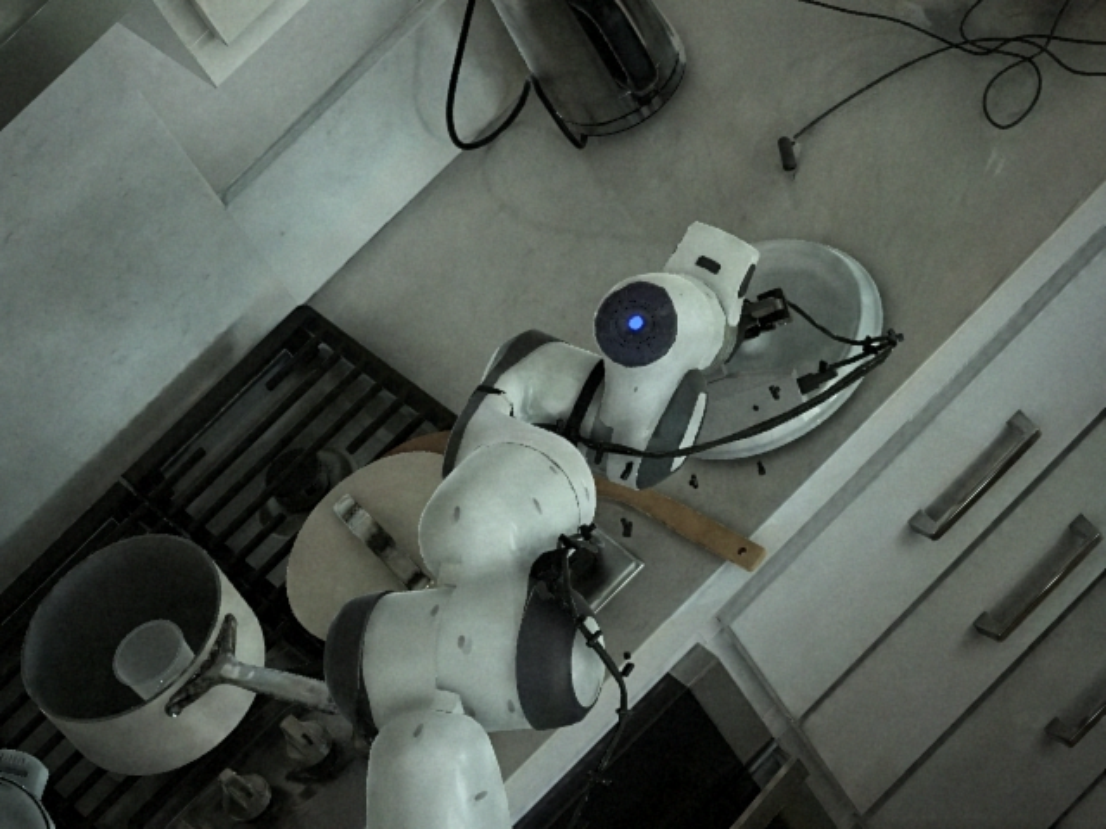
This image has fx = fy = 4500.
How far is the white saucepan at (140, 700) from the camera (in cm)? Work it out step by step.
Real size ≈ 19.4 cm
Edge pixels: (83, 754), (247, 603)
Size in the image = √((247 - 83)² + (754 - 603)²) = 223 px
Distance from the camera = focal length × real size / size in the image = 4500 × 19.4 / 223 = 391.5 cm
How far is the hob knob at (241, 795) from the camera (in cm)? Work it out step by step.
Real size ≈ 4.5 cm
Edge pixels: (223, 799), (271, 790)
Size in the image = √((271 - 223)² + (799 - 790)²) = 49 px
Distance from the camera = focal length × real size / size in the image = 4500 × 4.5 / 49 = 413.3 cm
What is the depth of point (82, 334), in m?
4.194
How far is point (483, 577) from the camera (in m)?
3.409
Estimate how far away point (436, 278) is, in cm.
428.0
